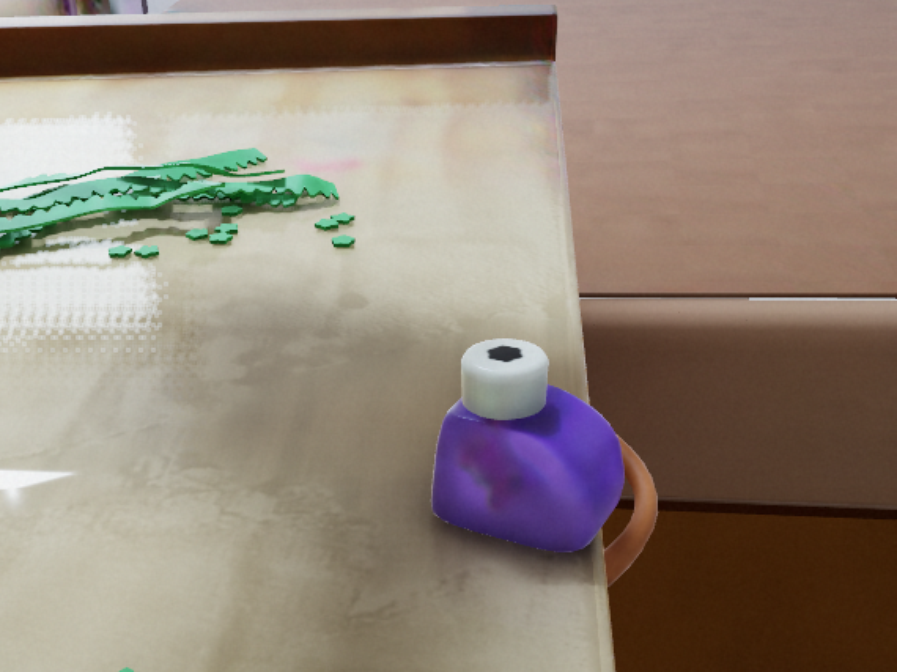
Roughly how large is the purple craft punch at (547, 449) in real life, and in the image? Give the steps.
Physical size ≈ 3.5 cm
Edge pixels: (442, 420), (624, 471)
Size in pixels = √((624 - 442)² + (471 - 420)²) = 189 px
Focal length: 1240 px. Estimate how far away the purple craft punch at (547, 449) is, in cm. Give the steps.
Depth = focal length × physical size / size in pixels = 1240 × 3.5 / 189 = 23.0 cm
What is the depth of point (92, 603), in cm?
21.9
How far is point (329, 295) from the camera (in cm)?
32.7
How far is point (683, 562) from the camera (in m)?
1.053
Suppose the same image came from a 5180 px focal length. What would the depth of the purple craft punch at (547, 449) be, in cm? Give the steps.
Depth = focal length × physical size / size in pixels = 5180 × 3.5 / 189 = 95.9 cm
